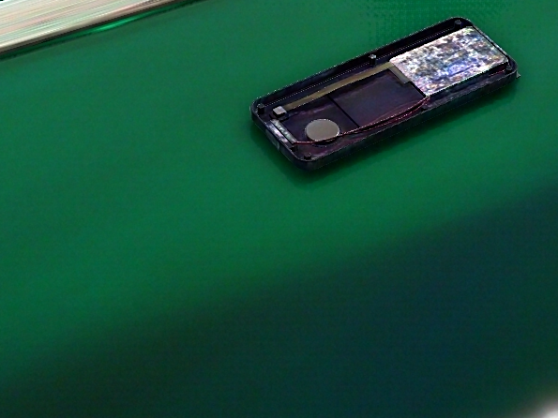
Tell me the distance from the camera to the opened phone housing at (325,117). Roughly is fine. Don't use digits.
Thirty-seven inches
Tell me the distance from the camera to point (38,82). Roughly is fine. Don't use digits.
Thirty-eight inches
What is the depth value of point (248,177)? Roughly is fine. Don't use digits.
Thirty-six inches
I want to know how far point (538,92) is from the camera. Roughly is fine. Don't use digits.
Thirty-eight inches
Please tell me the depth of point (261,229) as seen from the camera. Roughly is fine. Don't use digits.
Thirty-five inches
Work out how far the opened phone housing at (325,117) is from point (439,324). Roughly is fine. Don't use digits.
Six inches
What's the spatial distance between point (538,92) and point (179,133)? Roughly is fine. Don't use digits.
Seven inches
